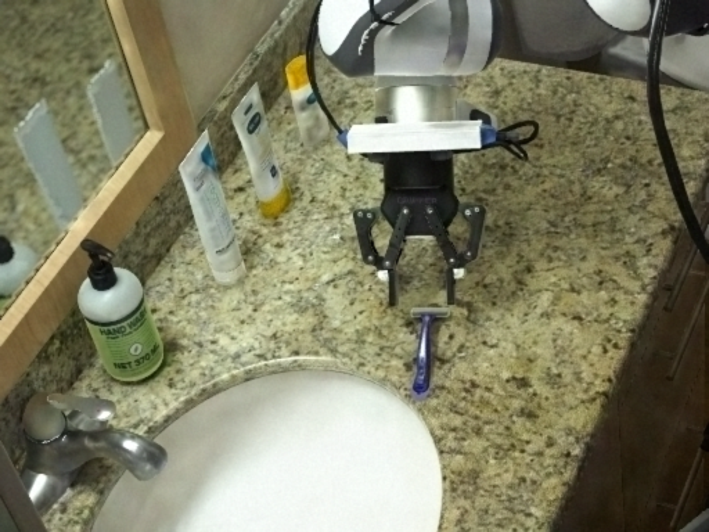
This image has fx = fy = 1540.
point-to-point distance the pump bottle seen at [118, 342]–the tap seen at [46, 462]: 0.14 meters
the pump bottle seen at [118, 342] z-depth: 1.61 meters
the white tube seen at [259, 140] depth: 1.74 meters
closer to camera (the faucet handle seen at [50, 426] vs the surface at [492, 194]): the faucet handle seen at [50, 426]
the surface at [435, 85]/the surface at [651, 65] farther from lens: the surface at [435, 85]
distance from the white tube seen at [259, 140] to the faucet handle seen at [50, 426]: 0.42 meters
